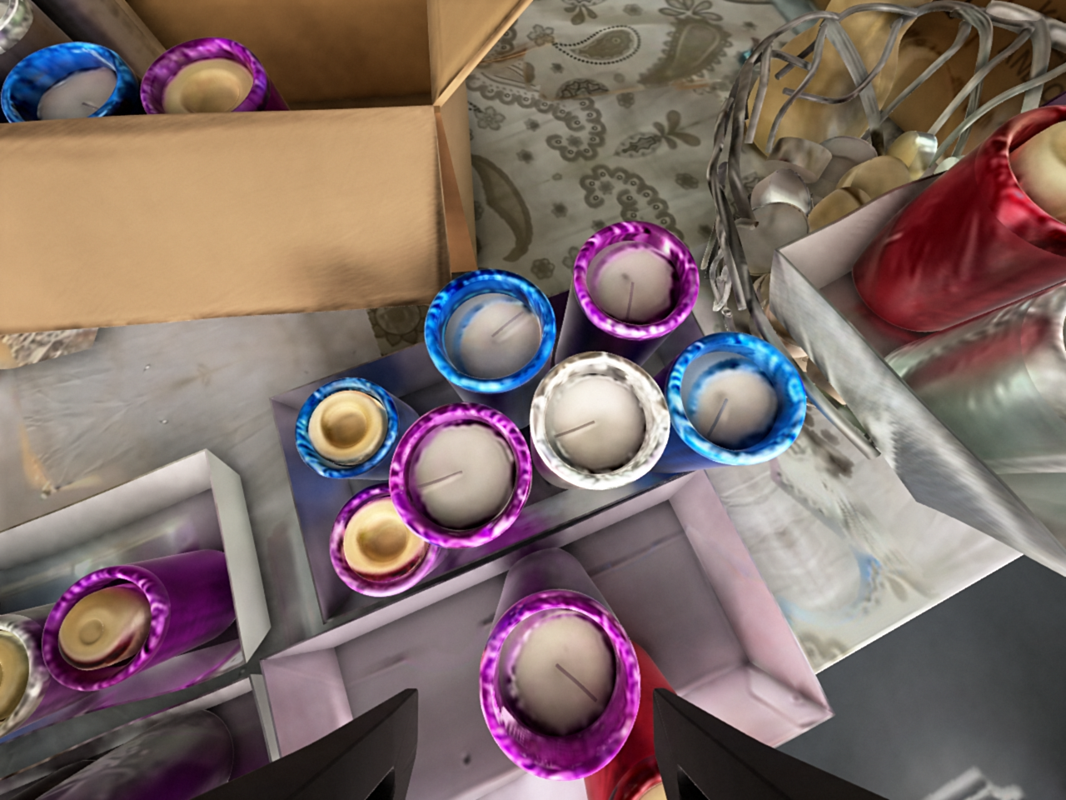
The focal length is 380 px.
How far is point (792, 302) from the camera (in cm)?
14.0
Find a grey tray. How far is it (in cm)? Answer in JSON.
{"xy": [944, 469], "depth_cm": 11.9}
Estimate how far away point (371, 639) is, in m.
0.218
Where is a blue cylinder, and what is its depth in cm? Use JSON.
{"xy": [745, 408], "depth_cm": 14.9}
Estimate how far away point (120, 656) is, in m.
0.167
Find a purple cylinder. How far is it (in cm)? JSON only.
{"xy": [549, 664], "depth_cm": 13.0}
